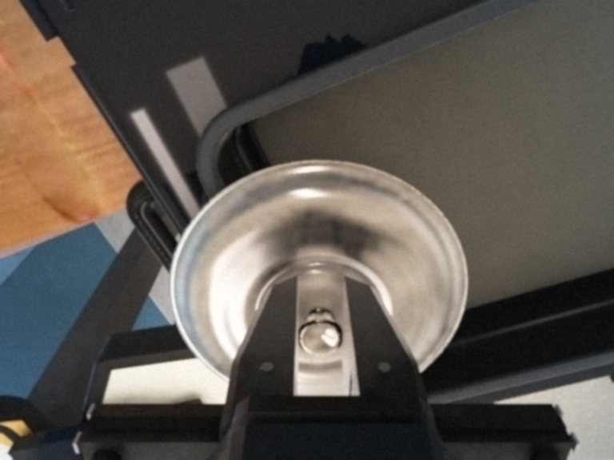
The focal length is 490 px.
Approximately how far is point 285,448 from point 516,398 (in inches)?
58.87

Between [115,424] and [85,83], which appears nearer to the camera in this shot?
[115,424]

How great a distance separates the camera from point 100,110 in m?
0.149

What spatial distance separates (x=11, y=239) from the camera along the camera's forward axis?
23.3cm

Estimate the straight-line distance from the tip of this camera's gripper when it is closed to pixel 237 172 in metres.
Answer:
0.061

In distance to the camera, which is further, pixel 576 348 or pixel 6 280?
pixel 6 280

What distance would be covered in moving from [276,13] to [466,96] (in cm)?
8.2

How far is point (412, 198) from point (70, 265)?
655mm

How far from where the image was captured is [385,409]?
0.069m

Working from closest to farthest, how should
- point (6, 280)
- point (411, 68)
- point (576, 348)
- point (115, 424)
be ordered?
point (115, 424) → point (411, 68) → point (576, 348) → point (6, 280)

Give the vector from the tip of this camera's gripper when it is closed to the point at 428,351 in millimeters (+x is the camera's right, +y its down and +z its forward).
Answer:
(36, 17, 17)

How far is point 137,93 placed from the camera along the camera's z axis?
0.484ft

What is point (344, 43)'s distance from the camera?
0.453ft

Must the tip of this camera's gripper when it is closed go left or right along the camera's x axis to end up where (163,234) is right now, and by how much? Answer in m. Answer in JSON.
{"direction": "left", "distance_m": 0.058}

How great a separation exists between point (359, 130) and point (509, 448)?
123mm

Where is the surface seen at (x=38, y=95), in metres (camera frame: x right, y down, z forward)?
(-0.107, -0.054, 0.195)

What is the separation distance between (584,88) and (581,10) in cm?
2.7

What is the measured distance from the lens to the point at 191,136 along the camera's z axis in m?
0.154

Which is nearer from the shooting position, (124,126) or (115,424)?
(115,424)

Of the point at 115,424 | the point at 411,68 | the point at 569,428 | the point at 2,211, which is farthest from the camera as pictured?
the point at 569,428

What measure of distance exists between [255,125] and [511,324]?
143mm

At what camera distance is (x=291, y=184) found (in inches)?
5.39

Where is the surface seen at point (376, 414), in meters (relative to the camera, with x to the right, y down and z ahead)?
(0.010, 0.026, 0.069)

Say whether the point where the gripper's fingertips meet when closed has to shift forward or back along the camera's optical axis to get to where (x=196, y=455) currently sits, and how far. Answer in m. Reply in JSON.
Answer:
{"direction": "back", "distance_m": 0.043}

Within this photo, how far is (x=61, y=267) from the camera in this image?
669 mm

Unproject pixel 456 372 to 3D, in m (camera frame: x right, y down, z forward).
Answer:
(0.065, 0.063, 0.216)

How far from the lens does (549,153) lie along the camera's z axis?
0.627 feet
